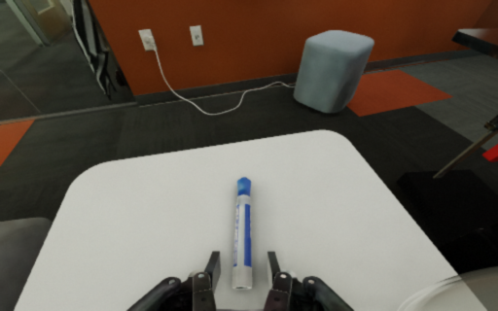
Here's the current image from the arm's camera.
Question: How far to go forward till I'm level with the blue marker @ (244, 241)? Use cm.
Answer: 0.7

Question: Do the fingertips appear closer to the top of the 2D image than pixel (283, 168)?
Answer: no

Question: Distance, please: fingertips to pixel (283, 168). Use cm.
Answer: 13.8

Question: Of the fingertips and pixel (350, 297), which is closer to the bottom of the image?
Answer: pixel (350, 297)

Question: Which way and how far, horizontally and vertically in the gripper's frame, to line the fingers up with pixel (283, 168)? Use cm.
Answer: right by 5.5, up by 8.4

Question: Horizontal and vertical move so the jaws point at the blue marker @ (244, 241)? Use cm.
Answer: right by 0.0, up by 1.5

